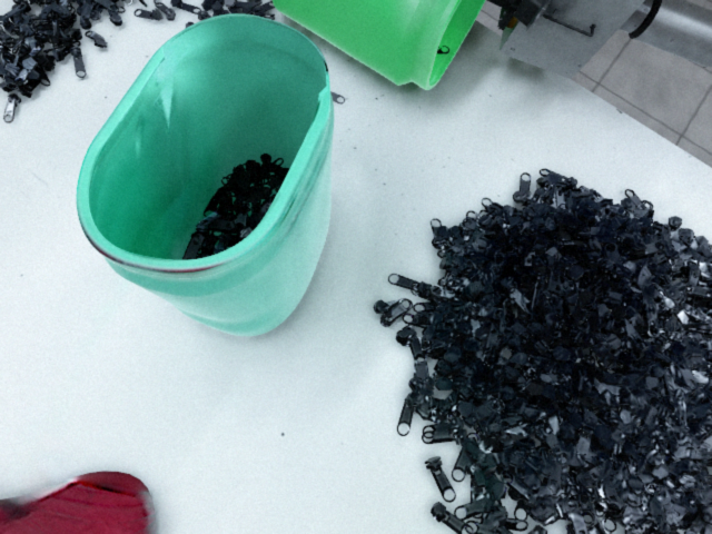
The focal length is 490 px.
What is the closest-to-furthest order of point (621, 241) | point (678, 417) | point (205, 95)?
1. point (205, 95)
2. point (678, 417)
3. point (621, 241)

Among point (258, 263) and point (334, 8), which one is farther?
point (334, 8)

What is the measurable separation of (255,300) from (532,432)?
248 millimetres

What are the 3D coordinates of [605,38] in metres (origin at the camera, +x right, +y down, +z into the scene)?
(0.232, -0.212, 0.454)

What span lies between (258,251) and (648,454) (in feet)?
1.173

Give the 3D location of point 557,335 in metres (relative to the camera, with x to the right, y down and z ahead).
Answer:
(0.177, 0.060, 0.429)

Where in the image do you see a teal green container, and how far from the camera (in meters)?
(254, 65), 0.350 meters

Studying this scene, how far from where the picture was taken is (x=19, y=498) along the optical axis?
364 millimetres

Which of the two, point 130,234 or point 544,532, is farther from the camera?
point 544,532

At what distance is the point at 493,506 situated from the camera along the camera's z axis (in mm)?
387

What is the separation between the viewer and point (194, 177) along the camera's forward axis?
407 mm

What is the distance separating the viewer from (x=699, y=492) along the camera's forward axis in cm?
39.7

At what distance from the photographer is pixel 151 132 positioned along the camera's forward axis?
0.322 m

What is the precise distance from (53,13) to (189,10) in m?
0.134

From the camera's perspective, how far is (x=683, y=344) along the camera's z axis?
428mm

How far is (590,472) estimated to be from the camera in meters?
0.382

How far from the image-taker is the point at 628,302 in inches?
17.05

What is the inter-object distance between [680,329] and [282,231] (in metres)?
0.383
